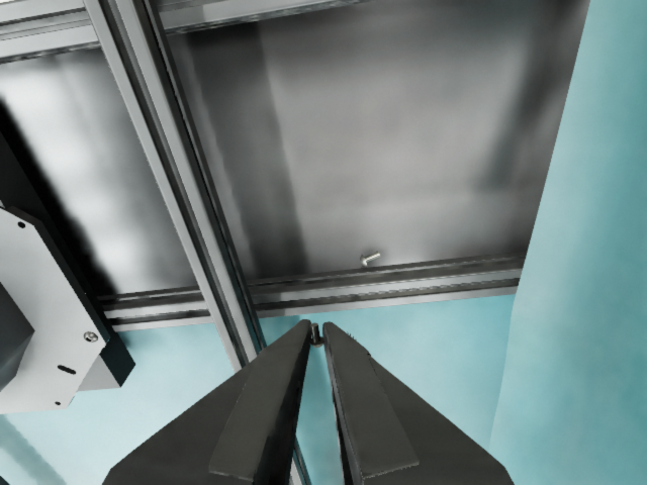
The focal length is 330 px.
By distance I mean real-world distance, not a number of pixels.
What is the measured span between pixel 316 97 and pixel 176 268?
0.484 feet

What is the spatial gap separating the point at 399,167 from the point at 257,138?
83 mm

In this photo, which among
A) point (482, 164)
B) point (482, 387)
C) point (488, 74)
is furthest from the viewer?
point (482, 387)

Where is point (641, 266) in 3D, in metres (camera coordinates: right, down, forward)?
(0.145, 0.011, 0.152)

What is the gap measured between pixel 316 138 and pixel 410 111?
0.174ft

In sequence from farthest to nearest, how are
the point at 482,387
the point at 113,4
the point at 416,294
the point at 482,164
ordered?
the point at 482,387
the point at 416,294
the point at 482,164
the point at 113,4

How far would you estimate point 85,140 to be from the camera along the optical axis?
19.2cm

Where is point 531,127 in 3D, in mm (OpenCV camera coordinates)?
(114, -63, 183)

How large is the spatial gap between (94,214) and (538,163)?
0.272 metres

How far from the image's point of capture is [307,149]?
0.628 ft

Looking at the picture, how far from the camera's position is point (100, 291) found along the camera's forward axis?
0.800ft

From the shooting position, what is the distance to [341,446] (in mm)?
94

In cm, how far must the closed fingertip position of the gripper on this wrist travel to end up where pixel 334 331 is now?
1.1

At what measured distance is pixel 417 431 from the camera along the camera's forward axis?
0.066 metres

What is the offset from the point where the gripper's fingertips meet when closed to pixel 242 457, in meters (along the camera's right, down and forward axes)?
(-0.012, 0.003, -0.069)

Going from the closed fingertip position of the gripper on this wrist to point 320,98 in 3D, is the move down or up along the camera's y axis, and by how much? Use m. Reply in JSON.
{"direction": "up", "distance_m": 0.111}

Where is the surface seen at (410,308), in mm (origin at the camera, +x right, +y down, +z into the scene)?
(60, 45, 229)

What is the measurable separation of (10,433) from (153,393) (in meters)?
0.168

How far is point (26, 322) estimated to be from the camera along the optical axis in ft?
0.668

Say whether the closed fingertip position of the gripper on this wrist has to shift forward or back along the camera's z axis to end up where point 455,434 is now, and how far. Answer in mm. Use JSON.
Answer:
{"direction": "back", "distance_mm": 63}

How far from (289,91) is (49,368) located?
23.9cm

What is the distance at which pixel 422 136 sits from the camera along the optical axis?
0.613 ft

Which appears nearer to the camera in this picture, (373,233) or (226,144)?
(226,144)

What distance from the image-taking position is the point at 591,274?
0.175 metres

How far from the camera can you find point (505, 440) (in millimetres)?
296

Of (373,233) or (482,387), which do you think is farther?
(482,387)

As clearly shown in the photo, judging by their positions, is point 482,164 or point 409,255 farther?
point 409,255
